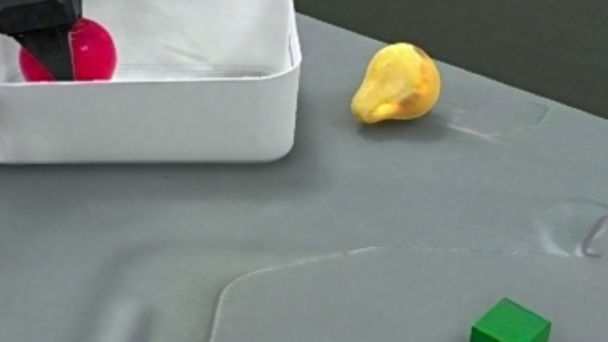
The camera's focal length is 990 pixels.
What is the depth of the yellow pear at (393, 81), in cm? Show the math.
Real span ≈ 7.5 cm
Endpoints: (361, 85), (439, 77)
Apparent span = √((439 - 361)² + (85 - 77)²) = 78 px
Distance = focal length · real span / apparent span = 990 · 7.5 / 78 = 95.2 cm
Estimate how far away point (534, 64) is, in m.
1.850
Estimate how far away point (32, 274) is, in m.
0.725
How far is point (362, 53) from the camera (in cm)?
111.0
